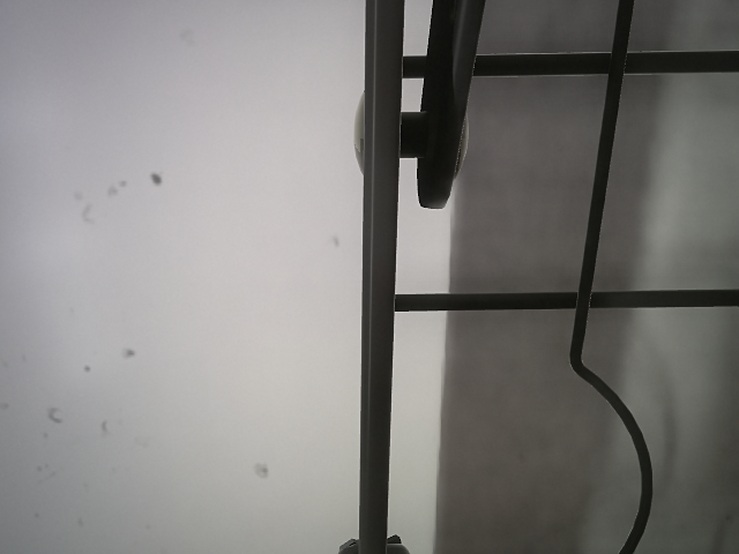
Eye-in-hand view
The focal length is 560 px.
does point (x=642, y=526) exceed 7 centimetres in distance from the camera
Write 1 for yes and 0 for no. 1
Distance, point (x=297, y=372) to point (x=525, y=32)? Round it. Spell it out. Eight centimetres
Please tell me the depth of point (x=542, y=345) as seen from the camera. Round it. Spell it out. Twelve centimetres
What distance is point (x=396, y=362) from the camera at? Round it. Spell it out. Twelve centimetres
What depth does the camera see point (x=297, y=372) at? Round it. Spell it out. Twelve centimetres
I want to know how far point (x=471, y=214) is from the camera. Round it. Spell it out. Eleven centimetres
